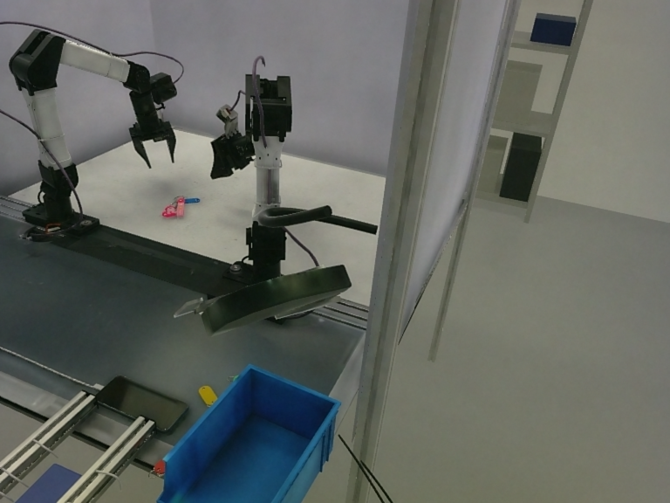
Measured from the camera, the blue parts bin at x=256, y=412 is 918 mm away.
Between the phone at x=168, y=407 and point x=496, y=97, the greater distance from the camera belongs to point x=496, y=97.
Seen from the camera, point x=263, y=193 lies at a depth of 1124 mm.
